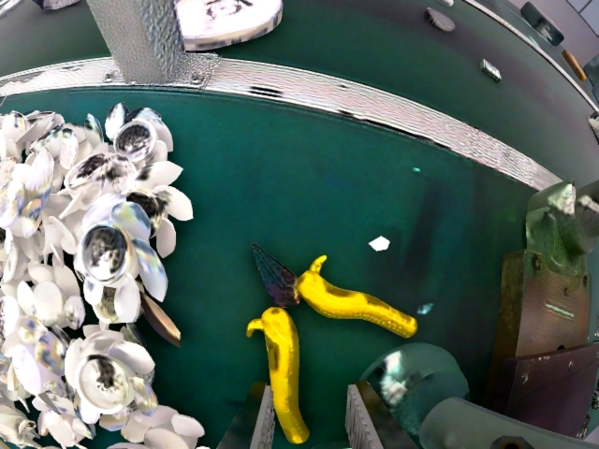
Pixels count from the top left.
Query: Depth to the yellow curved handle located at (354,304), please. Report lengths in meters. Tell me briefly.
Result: About 0.130 meters.
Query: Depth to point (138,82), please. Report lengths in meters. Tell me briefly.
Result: About 0.158 meters.
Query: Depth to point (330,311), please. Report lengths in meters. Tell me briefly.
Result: About 0.128 meters.
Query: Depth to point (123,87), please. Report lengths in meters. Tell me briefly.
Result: About 0.160 meters.
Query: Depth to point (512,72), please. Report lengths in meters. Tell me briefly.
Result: About 0.265 meters.
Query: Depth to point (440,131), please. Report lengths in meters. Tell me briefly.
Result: About 0.185 meters.
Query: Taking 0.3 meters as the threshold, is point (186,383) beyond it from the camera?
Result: No
